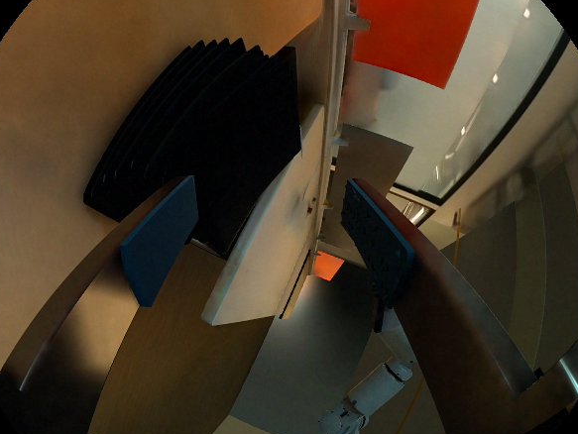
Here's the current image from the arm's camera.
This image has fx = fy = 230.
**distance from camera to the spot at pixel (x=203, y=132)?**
13.8 centimetres.

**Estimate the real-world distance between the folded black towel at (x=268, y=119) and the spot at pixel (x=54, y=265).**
22.5 centimetres.

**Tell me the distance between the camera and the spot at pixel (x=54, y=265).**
12.0 centimetres.

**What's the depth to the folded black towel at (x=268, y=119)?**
19.0 centimetres.

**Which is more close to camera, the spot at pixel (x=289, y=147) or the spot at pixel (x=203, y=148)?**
The spot at pixel (x=203, y=148).

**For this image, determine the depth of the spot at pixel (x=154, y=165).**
12.6 centimetres.

